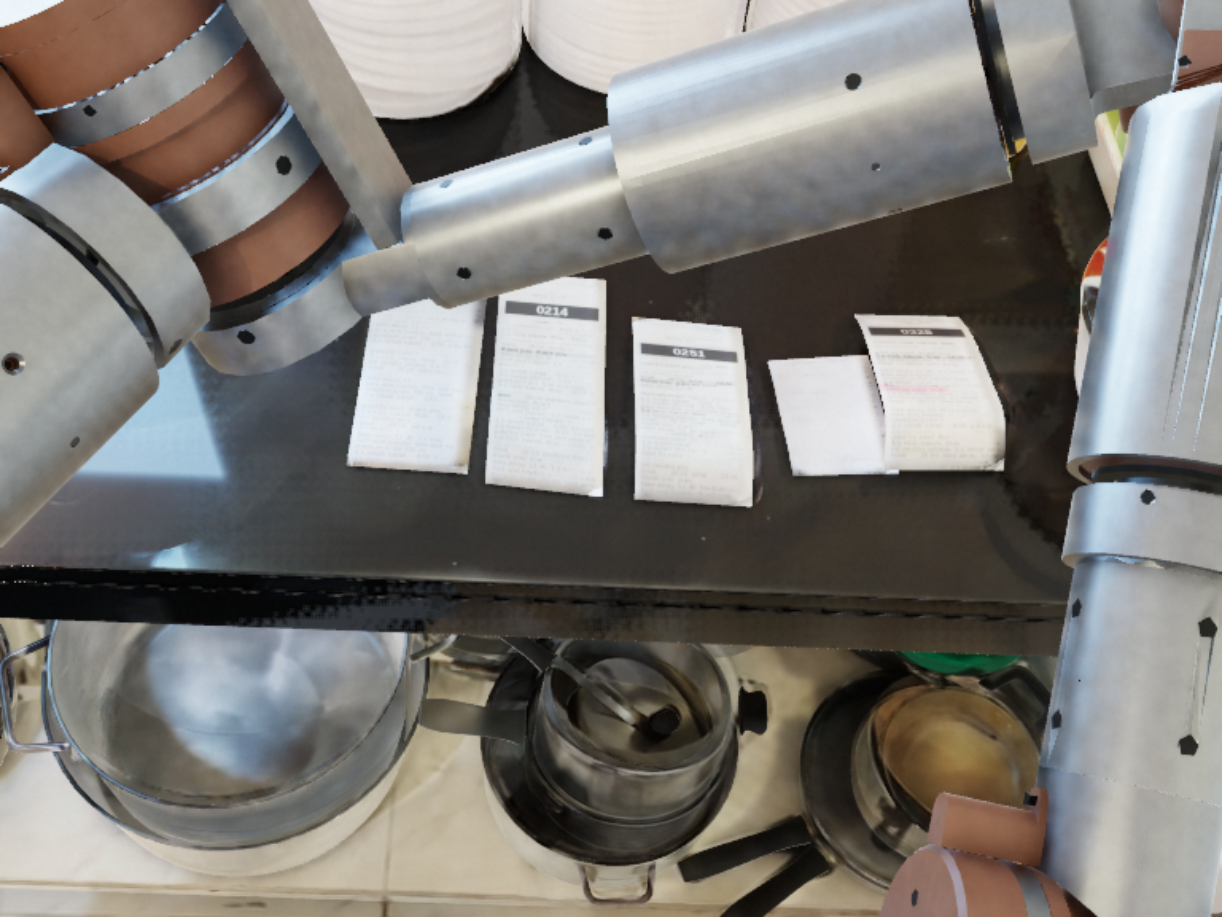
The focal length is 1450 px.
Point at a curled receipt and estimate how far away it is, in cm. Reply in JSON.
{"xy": [923, 422], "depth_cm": 98.5}
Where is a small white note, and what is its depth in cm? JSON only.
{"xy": [850, 427], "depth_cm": 100.5}
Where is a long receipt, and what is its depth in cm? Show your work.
Pixel: (552, 398)
Edges: (493, 384), (604, 387)
Apparent span = sqrt((604 - 493)^2 + (387 - 384)^2) = 111 px
Real span ≈ 7.7 cm
Depth = focal length * real span / apparent span = 1450 * 7.7 / 111 = 100.6 cm
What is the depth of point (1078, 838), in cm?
34.5
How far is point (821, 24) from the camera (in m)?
0.473
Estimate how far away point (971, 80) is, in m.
0.451
